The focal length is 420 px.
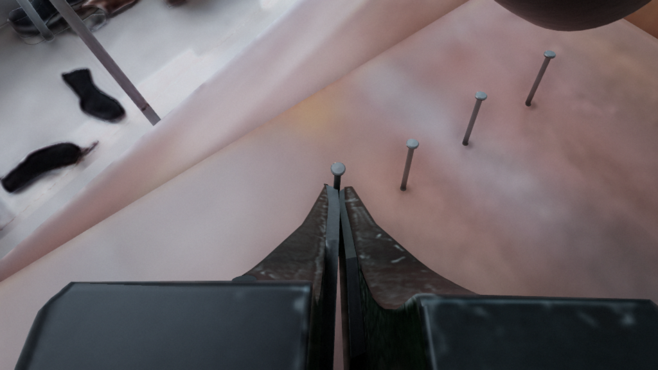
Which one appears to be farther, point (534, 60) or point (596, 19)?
point (534, 60)

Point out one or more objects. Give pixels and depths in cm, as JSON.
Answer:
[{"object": "black sock", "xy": [92, 97], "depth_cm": 114.7}, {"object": "nail", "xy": [336, 169], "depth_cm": 12.9}]

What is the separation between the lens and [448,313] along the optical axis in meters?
0.032

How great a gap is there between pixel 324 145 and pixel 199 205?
5.9cm

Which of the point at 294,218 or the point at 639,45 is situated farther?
the point at 639,45

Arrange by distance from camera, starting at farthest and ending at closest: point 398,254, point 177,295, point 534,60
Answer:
point 534,60
point 398,254
point 177,295

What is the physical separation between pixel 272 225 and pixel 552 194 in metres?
0.113

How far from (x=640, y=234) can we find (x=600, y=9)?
103 mm

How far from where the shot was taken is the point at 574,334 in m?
0.031

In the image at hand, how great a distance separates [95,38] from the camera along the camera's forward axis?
0.908 m

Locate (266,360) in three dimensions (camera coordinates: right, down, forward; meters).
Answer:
(-0.004, 0.012, 0.029)

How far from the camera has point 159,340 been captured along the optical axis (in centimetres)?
3.0

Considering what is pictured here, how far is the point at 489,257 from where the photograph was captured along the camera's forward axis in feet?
0.522

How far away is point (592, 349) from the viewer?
0.099ft

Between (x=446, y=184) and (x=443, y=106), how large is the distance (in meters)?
0.041

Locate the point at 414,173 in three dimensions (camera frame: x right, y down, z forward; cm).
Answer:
(3.6, -0.5, 17.8)

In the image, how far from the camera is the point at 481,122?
0.620 feet

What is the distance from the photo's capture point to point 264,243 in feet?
0.541
